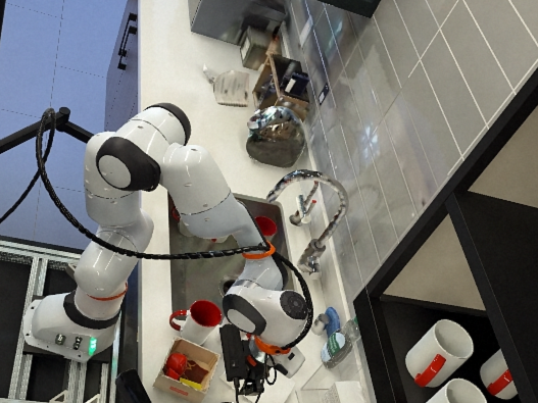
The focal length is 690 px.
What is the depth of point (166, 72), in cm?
263.8
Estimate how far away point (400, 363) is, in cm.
125.9
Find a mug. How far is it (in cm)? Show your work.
Location: (449, 336)
Opposite edges: (414, 378), (464, 328)
Apparent span = √((464 − 414)² + (378 − 328)²) = 71 px
Actual span ≈ 12.7 cm
Distance from the camera = focal length × actual span / apparent span = 690 × 12.7 / 71 = 123.4 cm
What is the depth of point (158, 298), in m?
1.941
